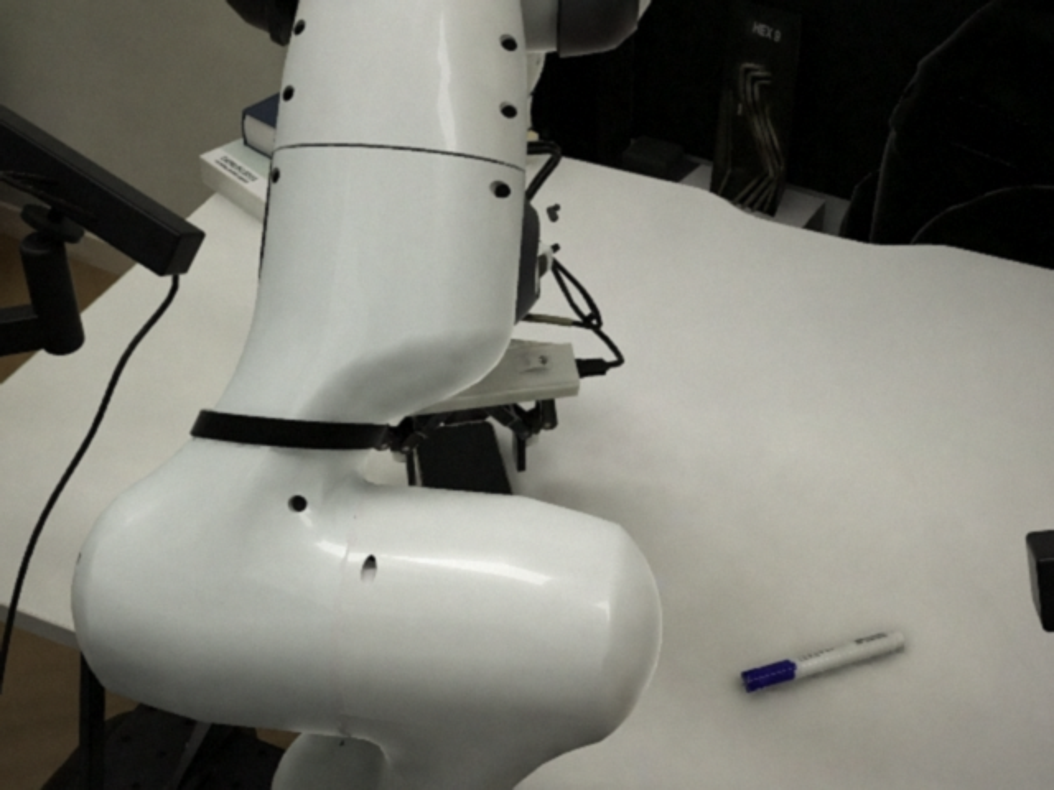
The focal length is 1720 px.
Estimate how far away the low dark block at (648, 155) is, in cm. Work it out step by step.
True size ≈ 6.9 cm
Opposite edges: (627, 149), (679, 164)
Apparent size = √((679 − 627)² + (164 − 149)²) = 54 px
Distance from the camera = focal length × true size / apparent size = 1720 × 6.9 / 54 = 219.8 cm
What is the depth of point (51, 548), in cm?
139.9
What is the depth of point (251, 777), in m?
1.147
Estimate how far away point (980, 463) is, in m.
1.469
